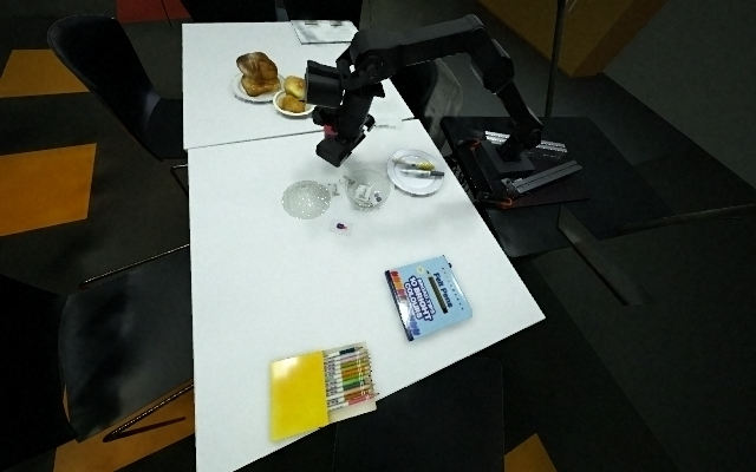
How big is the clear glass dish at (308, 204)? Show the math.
True size ~ 12.9 cm
Opposite edges: (281, 200), (330, 200)
Apparent size = 330 - 281 = 49 px
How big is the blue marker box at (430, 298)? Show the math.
True size ~ 15.9 cm
Opposite edges: (417, 262), (441, 329)
Apparent size = sqrt((441 - 417)**2 + (329 - 262)**2) = 71 px
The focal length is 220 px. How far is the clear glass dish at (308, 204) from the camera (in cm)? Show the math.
Distance from the camera = focal length * true size / apparent size = 220 * 12.9 / 49 = 57.9 cm
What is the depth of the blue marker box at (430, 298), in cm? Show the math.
Distance from the camera = focal length * true size / apparent size = 220 * 15.9 / 71 = 49.3 cm
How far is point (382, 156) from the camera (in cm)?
72.1
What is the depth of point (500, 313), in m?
0.537
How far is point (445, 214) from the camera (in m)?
0.650
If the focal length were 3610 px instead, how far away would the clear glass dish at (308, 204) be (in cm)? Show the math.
Distance from the camera = focal length * true size / apparent size = 3610 * 12.9 / 49 = 950.4 cm
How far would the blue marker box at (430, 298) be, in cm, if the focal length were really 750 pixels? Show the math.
Distance from the camera = focal length * true size / apparent size = 750 * 15.9 / 71 = 168.0 cm
